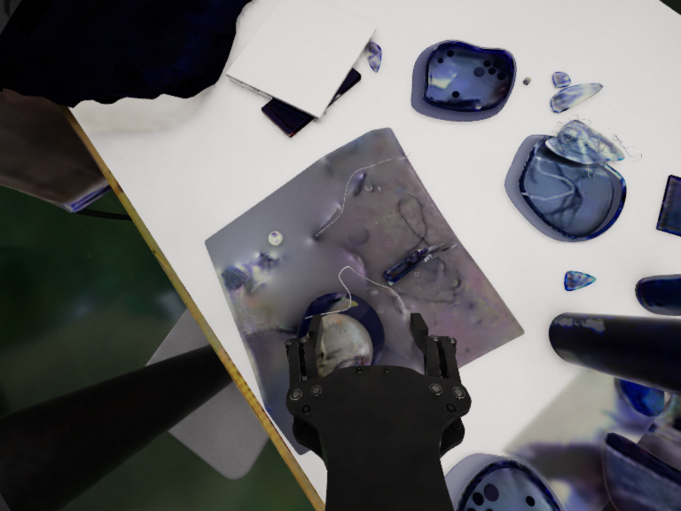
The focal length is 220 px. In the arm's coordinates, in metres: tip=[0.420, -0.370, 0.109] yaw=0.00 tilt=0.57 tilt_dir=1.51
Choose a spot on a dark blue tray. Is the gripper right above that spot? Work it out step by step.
Dark blue tray: pixel (440, 81)
Where the gripper would land: (359, 314)
Offset right in the picture ≈ 0.147 m
Offset up in the picture ≈ 0.374 m
Picture right, in the arm's axes = (cos(yaw), sin(yaw)) = (cos(0.00), sin(0.00)) = (1.000, 0.000)
Picture up, in the arm's axes = (-sin(yaw), cos(yaw)) = (0.000, 1.000)
Move = offset right · picture right + offset up · picture up = 0.147 · (1.000, 0.000) + 0.374 · (0.000, 1.000) = (0.147, 0.374) m
Goal = tip + move = (0.420, -0.370) + (0.147, 0.374) = (0.567, 0.004) m
Length of the move = √(0.147² + 0.374²) = 0.402 m
Lined up (within 0.02 m)? 0.402 ≥ 0.02, so no
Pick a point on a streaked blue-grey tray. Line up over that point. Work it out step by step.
Streaked blue-grey tray: pixel (587, 205)
Where the gripper would land: (359, 314)
Offset right in the picture ≈ 0.337 m
Offset up in the picture ≈ 0.149 m
Picture right, in the arm's axes = (cos(yaw), sin(yaw)) = (cos(0.00), sin(0.00)) = (1.000, 0.000)
Picture up, in the arm's axes = (-sin(yaw), cos(yaw)) = (0.000, 1.000)
Move = offset right · picture right + offset up · picture up = 0.337 · (1.000, 0.000) + 0.149 · (0.000, 1.000) = (0.337, 0.149) m
Goal = tip + move = (0.420, -0.370) + (0.337, 0.149) = (0.757, -0.221) m
Length of the move = √(0.337² + 0.149²) = 0.368 m
Lined up already (within 0.02 m)? 0.368 ≥ 0.02, so no
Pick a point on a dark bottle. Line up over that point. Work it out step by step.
Dark bottle: pixel (594, 347)
Where the gripper would land: (359, 314)
Offset right in the picture ≈ 0.246 m
Offset up in the picture ≈ -0.034 m
Picture right, in the arm's axes = (cos(yaw), sin(yaw)) = (cos(0.00), sin(0.00)) = (1.000, 0.000)
Picture up, in the arm's axes = (-sin(yaw), cos(yaw)) = (0.000, 1.000)
Move = offset right · picture right + offset up · picture up = 0.246 · (1.000, 0.000) + (-0.034) · (0.000, 1.000) = (0.246, -0.034) m
Goal = tip + move = (0.420, -0.370) + (0.246, -0.034) = (0.666, -0.404) m
Length of the move = √(0.246² + (-0.034)²) = 0.248 m
Lined up already (within 0.02 m)? 0.248 ≥ 0.02, so no
